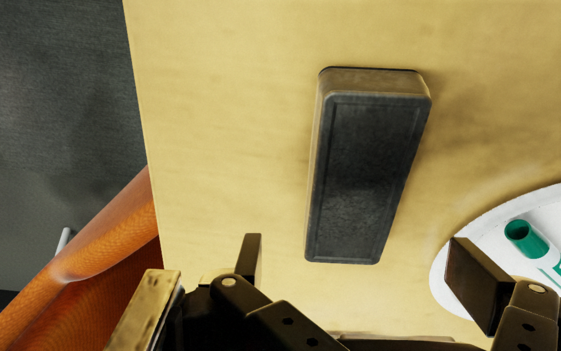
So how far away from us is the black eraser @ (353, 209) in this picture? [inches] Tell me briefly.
About 8.2 in.
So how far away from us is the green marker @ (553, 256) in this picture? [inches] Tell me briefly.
About 9.0 in.
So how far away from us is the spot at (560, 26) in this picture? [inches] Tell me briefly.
About 6.4 in.
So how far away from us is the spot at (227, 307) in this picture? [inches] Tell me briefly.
About 4.1 in.
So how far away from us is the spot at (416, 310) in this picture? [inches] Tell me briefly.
About 12.9 in.
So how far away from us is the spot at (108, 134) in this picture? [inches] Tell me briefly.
About 44.9 in.
